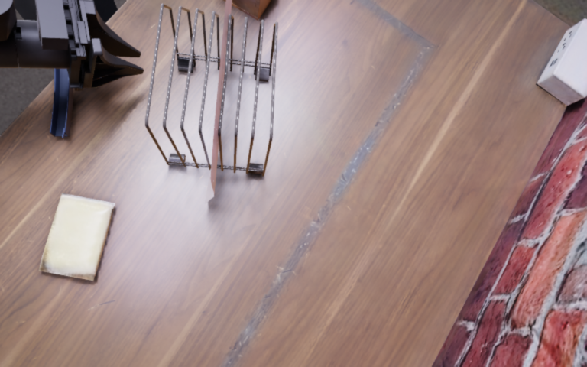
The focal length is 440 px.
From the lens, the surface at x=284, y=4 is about 77 cm away.
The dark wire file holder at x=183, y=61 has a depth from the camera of 70 cm.
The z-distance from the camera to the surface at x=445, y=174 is 75 cm.
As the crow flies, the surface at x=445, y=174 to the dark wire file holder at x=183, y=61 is 47 cm.
